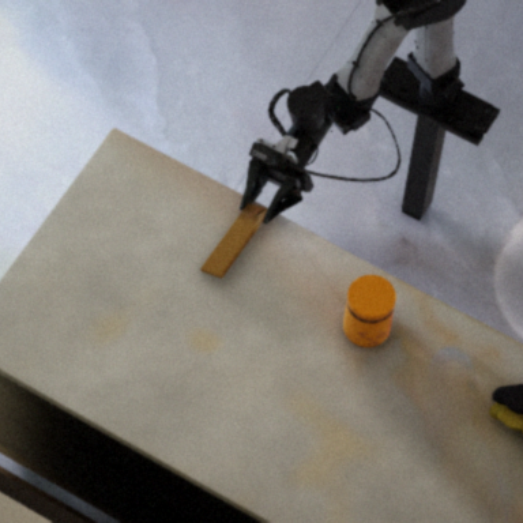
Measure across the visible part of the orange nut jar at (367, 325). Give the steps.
Actual size ~ 7.6 cm
Edges: (343, 322), (390, 329)
Size in the image = sqrt((390 - 343)**2 + (329 - 322)**2) = 48 px
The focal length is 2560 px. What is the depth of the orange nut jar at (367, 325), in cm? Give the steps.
Depth = focal length * actual size / size in the image = 2560 * 7.6 / 48 = 405.3 cm
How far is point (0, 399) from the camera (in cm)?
424.5
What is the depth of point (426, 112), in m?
4.447
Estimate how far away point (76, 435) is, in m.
4.181
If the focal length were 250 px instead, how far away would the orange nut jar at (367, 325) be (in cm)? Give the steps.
Depth = focal length * actual size / size in the image = 250 * 7.6 / 48 = 39.6 cm
